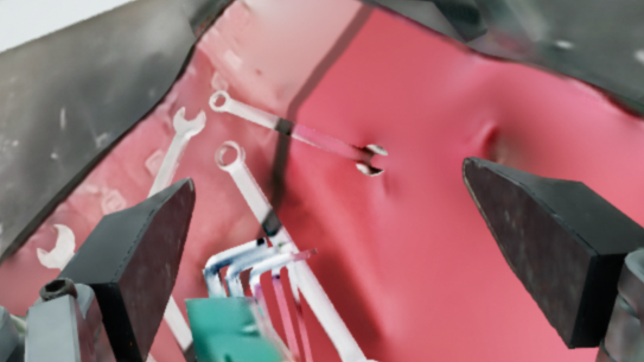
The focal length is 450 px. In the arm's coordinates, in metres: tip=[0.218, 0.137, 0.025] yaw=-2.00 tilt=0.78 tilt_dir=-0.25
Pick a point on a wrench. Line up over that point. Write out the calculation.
Wrench: pixel (356, 156)
Spot straight below the gripper: (360, 239)
Offset right in the image ≈ 0.003 m
Offset up in the image ≈ 0.048 m
Image right, in the arm's axes = (cos(yaw), sin(yaw)) = (cos(-2.00), sin(-2.00)) = (-0.416, -0.909)
Image up, in the arm's axes = (-sin(yaw), cos(yaw)) = (0.909, -0.416)
Move = offset right · image right + offset up · image up = 0.003 · (-0.416, -0.909) + 0.048 · (0.909, -0.416) = (0.042, -0.023) m
New position = tip + move = (0.218, 0.137) + (0.042, -0.023) = (0.260, 0.114) m
Distance to move = √(0.042² + (-0.023)²) = 0.048 m
Lined up to begin with (within 0.02 m)? 0.048 ≥ 0.02, so no
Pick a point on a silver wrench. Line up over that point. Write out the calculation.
Silver wrench: pixel (304, 279)
Spot straight below the gripper: (360, 239)
Offset right in the image ≈ -0.032 m
Offset up in the image ≈ -0.019 m
Image right, in the arm's axes = (cos(yaw), sin(yaw)) = (cos(-2.00), sin(-2.00)) = (-0.416, -0.909)
Image up, in the arm's axes = (-sin(yaw), cos(yaw)) = (0.909, -0.416)
Move = offset right · image right + offset up · image up = -0.032 · (-0.416, -0.909) + (-0.019) · (0.909, -0.416) = (-0.004, 0.037) m
New position = tip + move = (0.218, 0.137) + (-0.004, 0.037) = (0.214, 0.174) m
Distance to move = √((-0.004)² + 0.037²) = 0.037 m
Lined up to begin with (within 0.02 m)? 0.037 ≥ 0.02, so no
